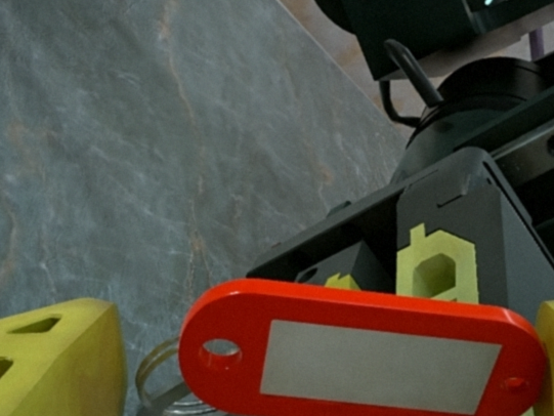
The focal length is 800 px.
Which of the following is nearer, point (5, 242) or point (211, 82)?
point (5, 242)

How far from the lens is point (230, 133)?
1.588 feet

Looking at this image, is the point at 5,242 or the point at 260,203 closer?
the point at 5,242

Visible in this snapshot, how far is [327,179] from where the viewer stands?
0.552m

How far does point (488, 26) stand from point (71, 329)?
7.49 inches

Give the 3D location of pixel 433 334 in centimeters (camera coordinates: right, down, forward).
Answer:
(1.9, 1.6, 9.7)

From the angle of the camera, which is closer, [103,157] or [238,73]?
[103,157]

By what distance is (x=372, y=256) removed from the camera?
186 millimetres

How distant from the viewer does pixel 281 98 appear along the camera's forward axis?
0.566 m

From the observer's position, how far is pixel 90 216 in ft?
1.150

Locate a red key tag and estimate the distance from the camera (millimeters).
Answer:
(448, 360), 100 millimeters

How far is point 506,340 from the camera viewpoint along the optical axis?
0.319 ft

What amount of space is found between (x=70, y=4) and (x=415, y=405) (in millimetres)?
371

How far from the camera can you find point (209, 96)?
0.488m

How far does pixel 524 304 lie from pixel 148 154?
0.959 ft

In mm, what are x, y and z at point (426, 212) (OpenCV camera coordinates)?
(32, 1, 167)

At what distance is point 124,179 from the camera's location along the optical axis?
1.254 ft

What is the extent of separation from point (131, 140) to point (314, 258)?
0.740 ft
